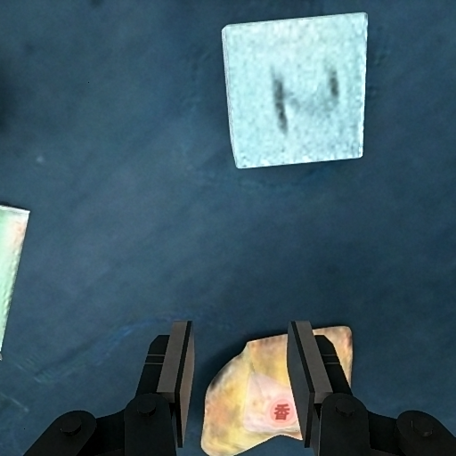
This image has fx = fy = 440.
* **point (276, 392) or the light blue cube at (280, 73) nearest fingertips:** light blue cube at (280, 73)
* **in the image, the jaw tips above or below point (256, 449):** above
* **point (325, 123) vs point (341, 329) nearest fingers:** point (325, 123)
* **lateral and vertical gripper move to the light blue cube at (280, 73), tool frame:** 21 mm to the right; 86 mm up
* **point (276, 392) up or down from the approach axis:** down
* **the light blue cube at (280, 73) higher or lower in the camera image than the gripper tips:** higher
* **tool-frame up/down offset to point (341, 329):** 115 mm down
